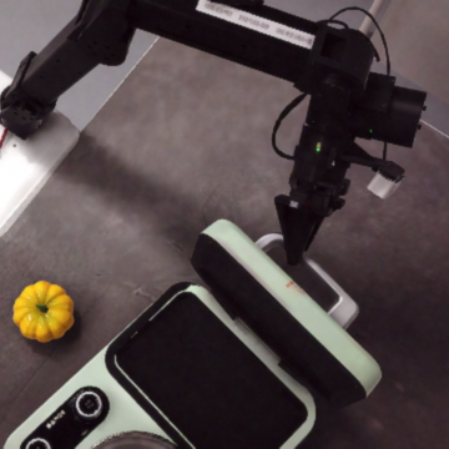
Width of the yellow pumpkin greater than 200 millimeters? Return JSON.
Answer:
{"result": false}
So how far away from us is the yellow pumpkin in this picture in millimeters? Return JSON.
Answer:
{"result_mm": 1141}
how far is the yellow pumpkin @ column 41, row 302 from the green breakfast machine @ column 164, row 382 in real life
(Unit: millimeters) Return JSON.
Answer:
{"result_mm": 193}
